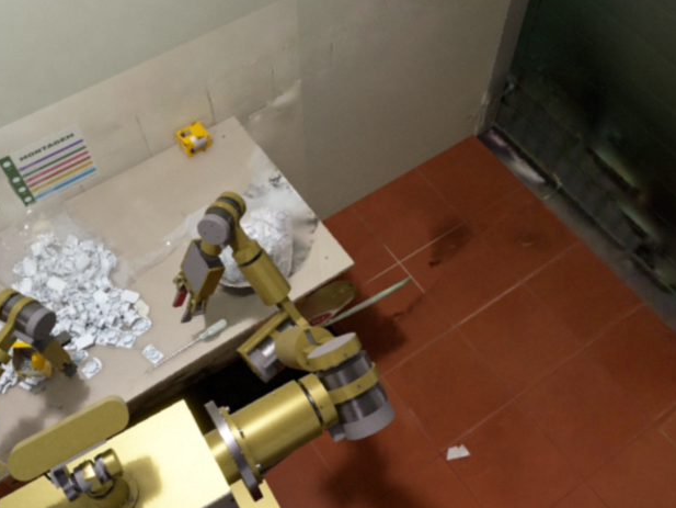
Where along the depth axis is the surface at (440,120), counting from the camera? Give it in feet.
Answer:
Close to 10 feet.
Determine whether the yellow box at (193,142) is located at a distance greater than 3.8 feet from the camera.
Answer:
yes
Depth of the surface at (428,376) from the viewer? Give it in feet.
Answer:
Looks like 9 feet.
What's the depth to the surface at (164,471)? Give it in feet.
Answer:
It's 4 feet away.
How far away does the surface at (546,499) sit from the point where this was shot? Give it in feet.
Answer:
That's 8 feet.
